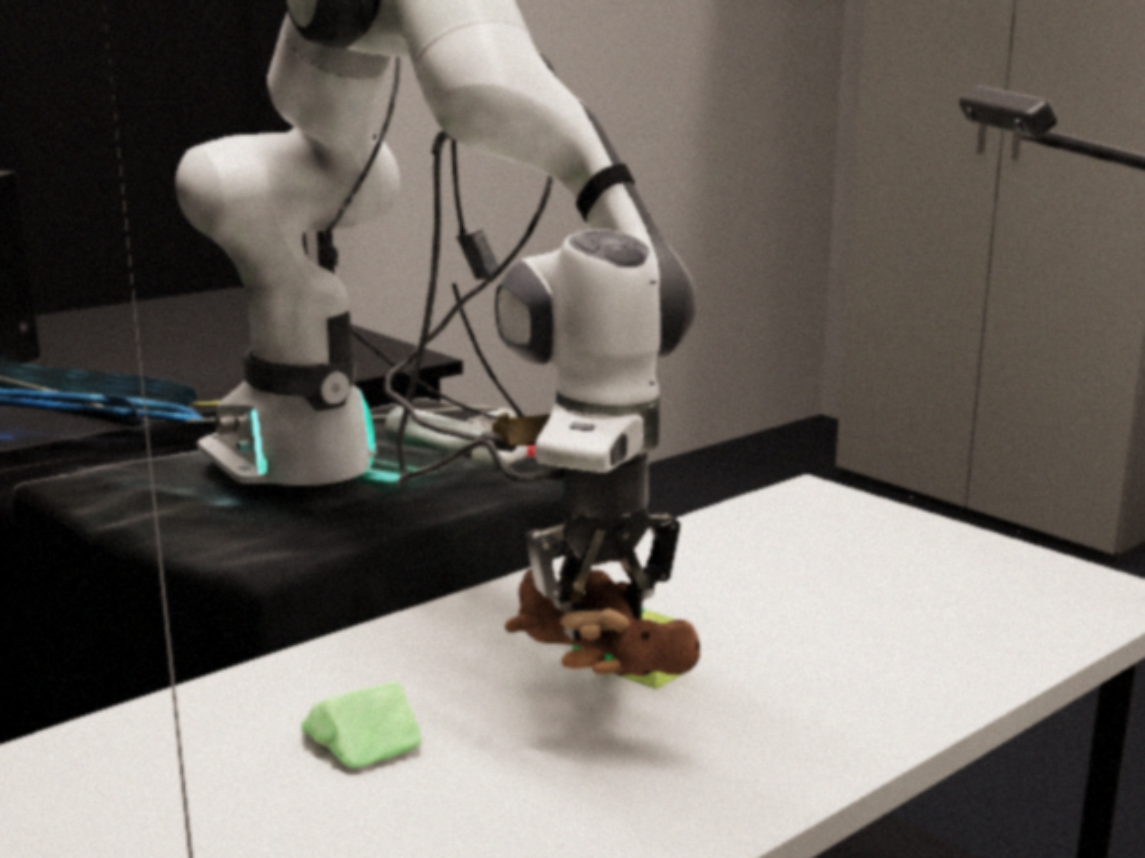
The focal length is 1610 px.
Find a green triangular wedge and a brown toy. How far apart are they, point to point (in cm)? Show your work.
Green triangular wedge: pixel (375, 708), depth ~ 144.6 cm
Brown toy: pixel (677, 646), depth ~ 141.6 cm
Gap in the image plane ~ 27.8 cm
Depth gap = 144.6 - 141.6 = 3.0 cm
Distance = sqrt(gap in the image plane**2 + depth gap**2) = sqrt(27.8**2 + 3.0**2) = 28.0 cm
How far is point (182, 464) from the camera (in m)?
1.998
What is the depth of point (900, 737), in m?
1.541
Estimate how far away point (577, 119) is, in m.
1.469
